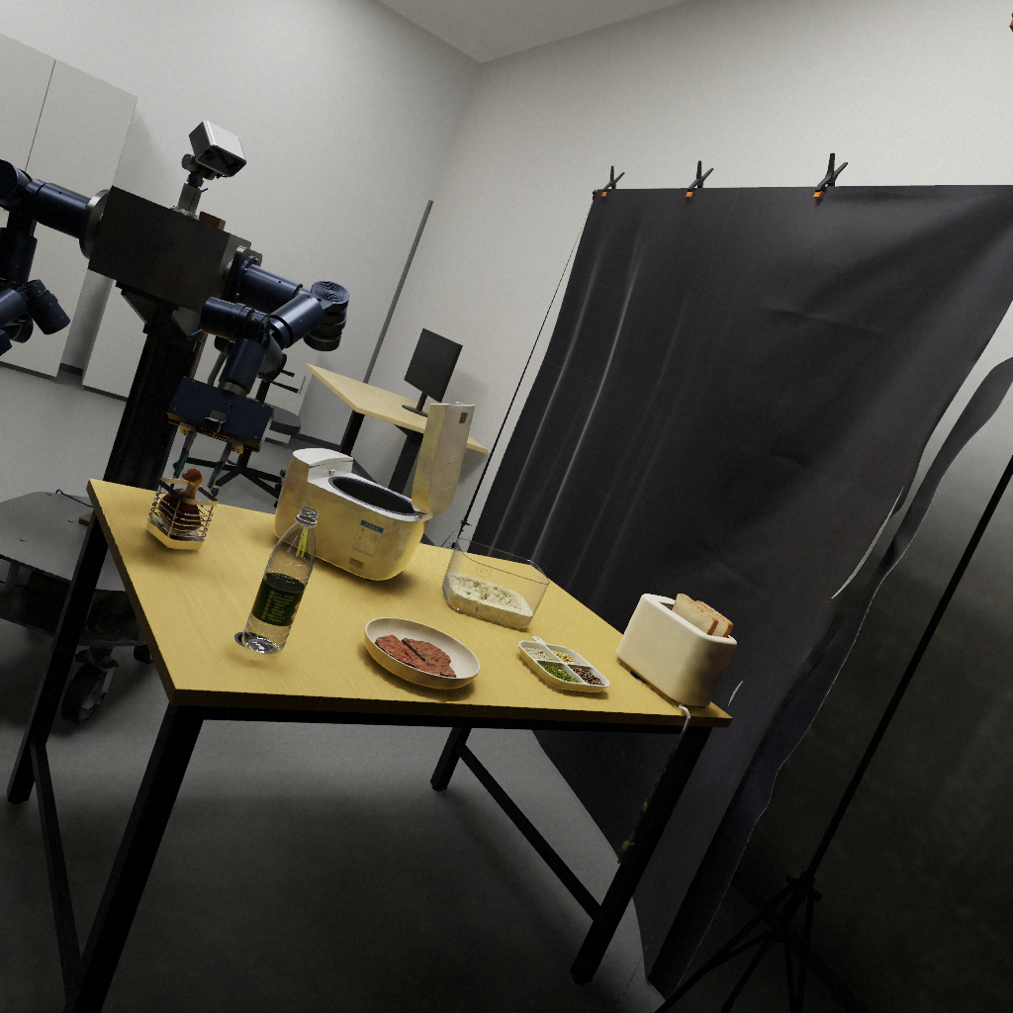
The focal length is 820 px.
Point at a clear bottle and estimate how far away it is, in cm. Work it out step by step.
Pixel: (275, 620)
Edge pixels: (259, 653), (310, 507)
Span in the image = sqrt((310 - 259)**2 + (653 - 507)**2) = 155 px
Actual span ~ 23.1 cm
Depth = focal length * actual span / span in the image = 820 * 23.1 / 155 = 122.2 cm
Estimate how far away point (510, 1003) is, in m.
1.769
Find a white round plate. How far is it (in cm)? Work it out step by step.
Pixel: (470, 667)
Edge pixels: (364, 631), (475, 676)
Span in the image = sqrt((475 - 364)**2 + (676 - 631)**2) = 120 px
Actual span ~ 20.6 cm
Depth = focal length * actual span / span in the image = 820 * 20.6 / 120 = 140.8 cm
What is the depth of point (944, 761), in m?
2.156
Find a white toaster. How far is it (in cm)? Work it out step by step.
Pixel: (691, 658)
Edge pixels: (628, 623), (720, 681)
Span in the image = sqrt((720 - 628)**2 + (681 - 623)**2) = 109 px
Actual span ~ 23.2 cm
Depth = focal length * actual span / span in the image = 820 * 23.2 / 109 = 174.5 cm
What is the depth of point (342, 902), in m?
1.862
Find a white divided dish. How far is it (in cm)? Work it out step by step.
Pixel: (585, 686)
Edge pixels: (519, 646), (603, 688)
Span in the image = sqrt((603 - 519)**2 + (688 - 646)**2) = 94 px
Actual span ~ 18.2 cm
Depth = focal length * actual span / span in the image = 820 * 18.2 / 94 = 158.8 cm
